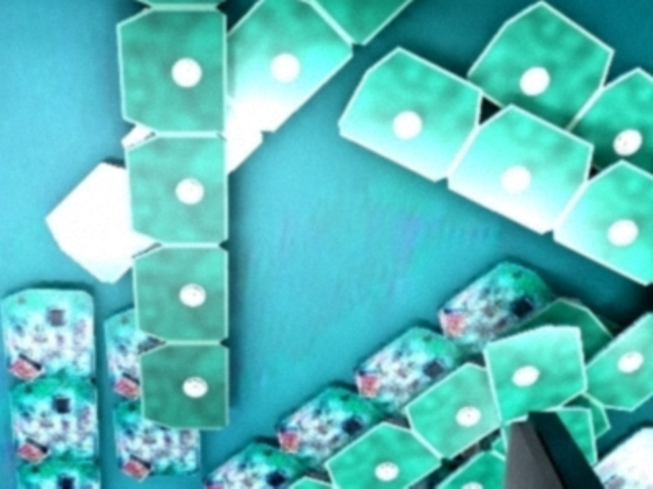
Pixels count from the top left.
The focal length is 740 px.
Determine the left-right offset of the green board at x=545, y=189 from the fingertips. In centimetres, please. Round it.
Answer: right 7
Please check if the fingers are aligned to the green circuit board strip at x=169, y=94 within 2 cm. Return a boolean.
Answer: false
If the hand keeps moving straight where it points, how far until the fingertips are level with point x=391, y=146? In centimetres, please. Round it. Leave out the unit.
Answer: 8
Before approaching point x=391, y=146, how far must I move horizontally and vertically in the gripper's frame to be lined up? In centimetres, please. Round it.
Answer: right 3 and up 2
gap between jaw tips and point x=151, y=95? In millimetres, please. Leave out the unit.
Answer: 85
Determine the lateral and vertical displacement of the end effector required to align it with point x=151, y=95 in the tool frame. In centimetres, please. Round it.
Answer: left 2 and up 3
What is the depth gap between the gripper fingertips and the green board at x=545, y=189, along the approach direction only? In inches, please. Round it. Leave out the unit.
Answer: 3
